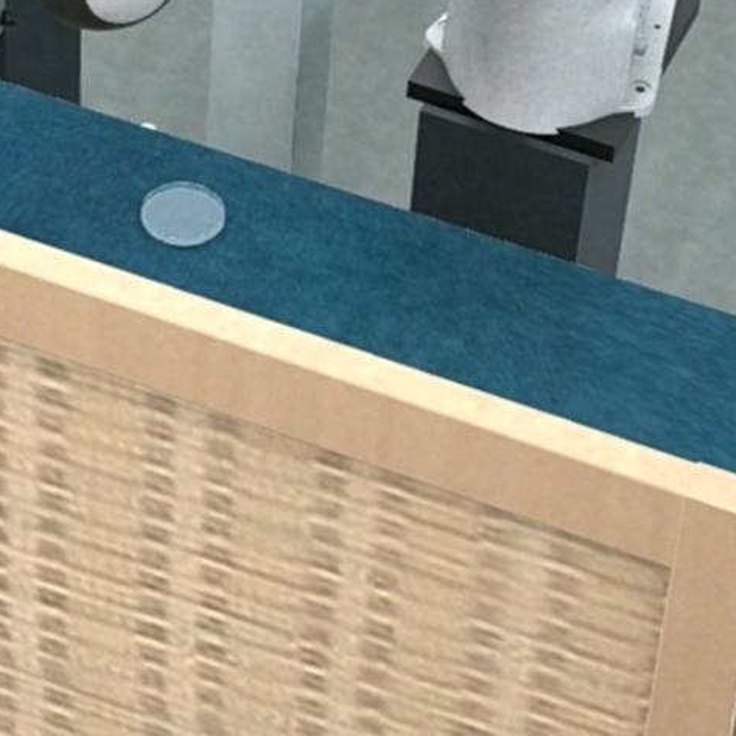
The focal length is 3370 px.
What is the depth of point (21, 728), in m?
1.230
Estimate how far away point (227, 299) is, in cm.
243.4
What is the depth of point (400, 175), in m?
3.651
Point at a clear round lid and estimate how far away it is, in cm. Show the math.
Location: (195, 207)
Opposite edges: (141, 213), (224, 213)
Apparent size = 224 − 141 = 83 px
Actual size ≈ 6.1 cm
Depth = focal length × actual size / apparent size = 3370 × 6.1 / 83 = 247.7 cm
